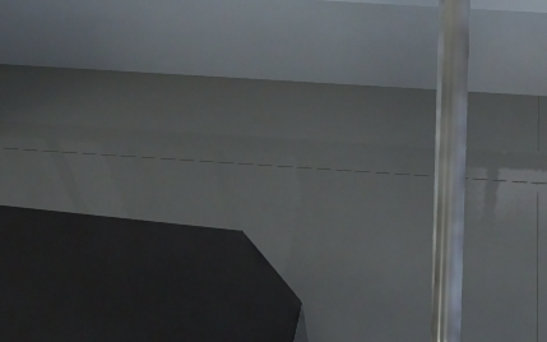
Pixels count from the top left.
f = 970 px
Q: From where this photo was taken, how far away is point (184, 322) (cm)? A rough figure will do.
A: About 75 cm.
Q: How far from the camera would you say the silvery wire hanger at (453, 29) is (cm)? A rough figure will do.
A: About 10 cm.
Q: Q: distance between point (184, 322) and the silvery wire hanger at (453, 29) (cm)? A rough figure will do.
A: About 67 cm.
